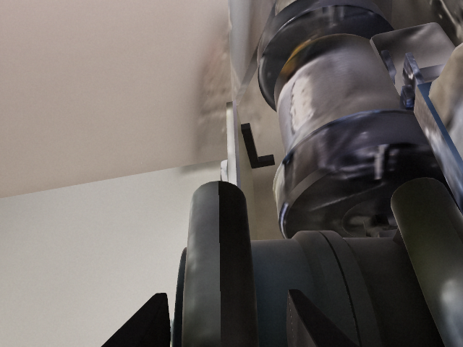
Question: In this camera frame, is the surface at (440, 210) above or below where the gripper is pointing, i.e. should it move up or down?
Answer: up

Question: Which way should you move, and how far in each direction, so you point directly at the surface at (218, 241), in centimetres?
Answer: 0.3 to the left / 1.0 up

Question: Given the gripper's current pointing direction, how far ahead of the fingertips is the surface at (317, 60), in centimetres? Just the number.
Answer: 38.4

